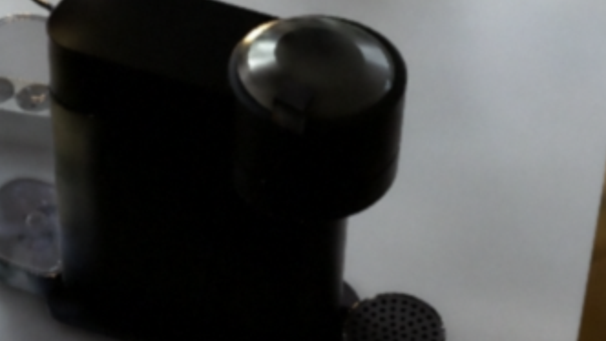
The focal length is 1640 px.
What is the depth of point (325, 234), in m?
1.305
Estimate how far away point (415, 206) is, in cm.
155.1
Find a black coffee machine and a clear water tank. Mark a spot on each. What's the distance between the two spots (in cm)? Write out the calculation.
Black coffee machine: at (161, 194), depth ≈ 129.5 cm
Clear water tank: at (10, 112), depth ≈ 129.3 cm
Offset in the image plane ≈ 13.5 cm
Depth offset = 129.5 - 129.3 = 0.2 cm
Distance = √(offset in the image plane² + depth offset²) = √(13.5² + 0.2²) = 13.5 cm
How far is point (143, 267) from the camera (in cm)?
135.2
